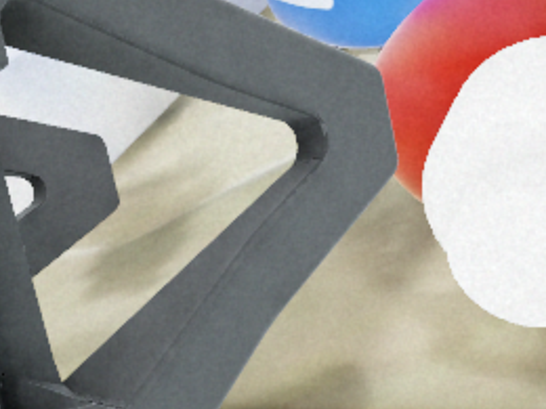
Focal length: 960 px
1. How far apart are the point at (202, 61) and the point at (15, 248) in real space, point to point?
1.2 inches
2. Camera-to-point at (51, 28) range?
3.5 inches
3. Farther one, the point at (439, 372) or the point at (198, 330)?
the point at (439, 372)
